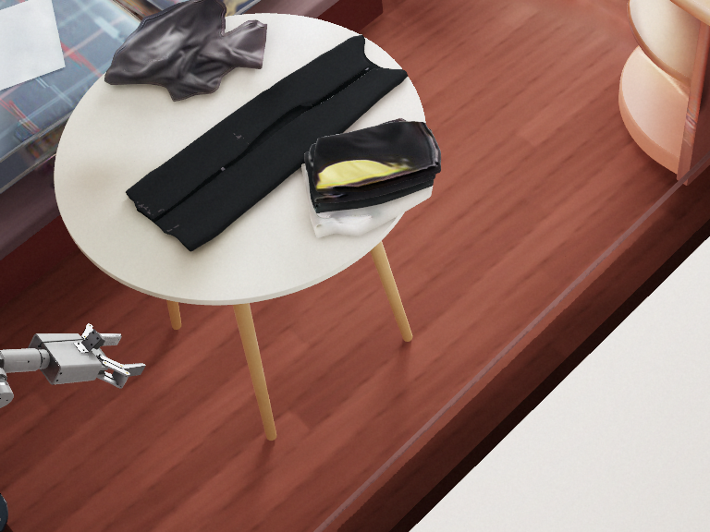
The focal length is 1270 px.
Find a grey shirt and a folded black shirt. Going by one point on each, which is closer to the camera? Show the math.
Grey shirt: at (200, 47), depth ≈ 287.9 cm
Folded black shirt: at (322, 197), depth ≈ 254.4 cm
Depths: 254.4 < 287.9
Closer to the camera: folded black shirt
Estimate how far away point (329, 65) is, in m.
2.84
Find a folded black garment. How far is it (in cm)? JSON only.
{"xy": [417, 187], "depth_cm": 256.4}
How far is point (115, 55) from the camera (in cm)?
288.0
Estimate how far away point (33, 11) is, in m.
3.35
